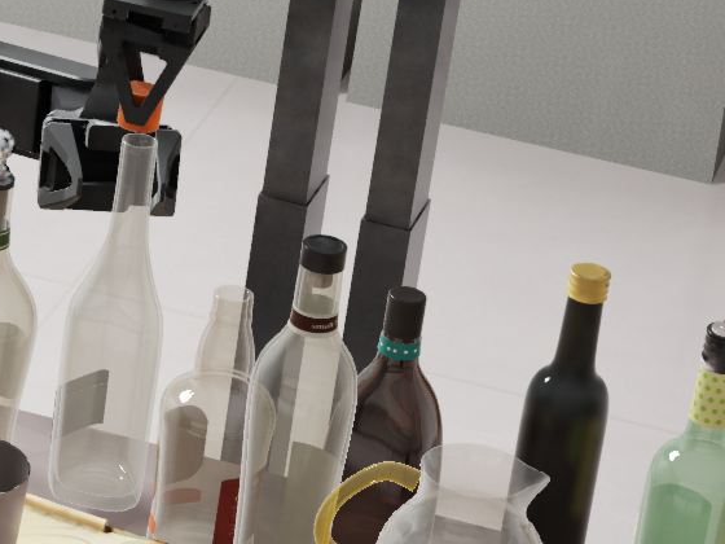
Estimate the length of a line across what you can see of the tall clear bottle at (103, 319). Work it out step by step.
Actual size ≈ 7.4 cm
Endpoints: (66, 315), (163, 327)
Apparent size = sqrt((163 - 66)^2 + (327 - 315)^2) = 98 px
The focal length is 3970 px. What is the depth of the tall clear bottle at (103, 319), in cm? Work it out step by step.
Depth = focal length * actual size / apparent size = 3970 * 7.4 / 98 = 299.8 cm
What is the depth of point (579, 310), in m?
2.907
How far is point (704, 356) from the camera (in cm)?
275.5
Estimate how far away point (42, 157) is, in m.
3.044
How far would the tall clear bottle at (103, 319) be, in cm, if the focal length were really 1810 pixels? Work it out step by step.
Depth = focal length * actual size / apparent size = 1810 * 7.4 / 98 = 136.7 cm
